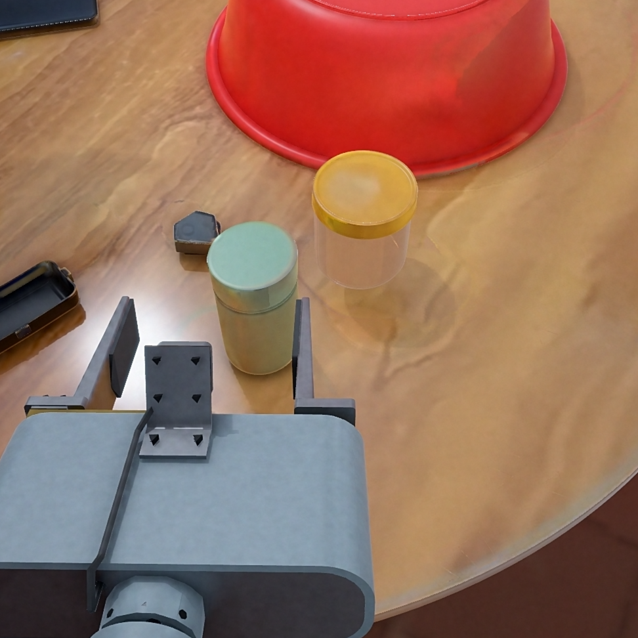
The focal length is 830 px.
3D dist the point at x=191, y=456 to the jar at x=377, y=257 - 38.2 centimeters
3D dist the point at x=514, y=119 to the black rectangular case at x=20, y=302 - 50.1 centimeters
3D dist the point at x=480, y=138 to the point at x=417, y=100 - 8.5 centimeters
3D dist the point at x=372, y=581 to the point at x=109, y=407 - 17.3 centimeters
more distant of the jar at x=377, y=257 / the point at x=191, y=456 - the jar at x=377, y=257
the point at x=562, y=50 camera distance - 89.9 centimeters
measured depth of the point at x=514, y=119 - 82.2 centimeters
